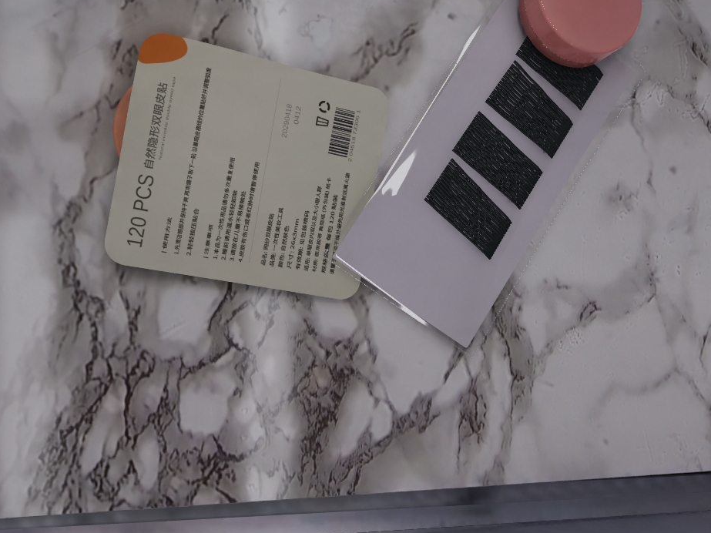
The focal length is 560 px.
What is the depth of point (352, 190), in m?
0.26
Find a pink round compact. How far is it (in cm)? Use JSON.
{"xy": [578, 18], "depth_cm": 25.8}
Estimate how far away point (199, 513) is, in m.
0.26
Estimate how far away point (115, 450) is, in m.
0.24
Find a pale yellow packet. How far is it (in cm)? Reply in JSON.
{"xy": [266, 181], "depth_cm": 24.7}
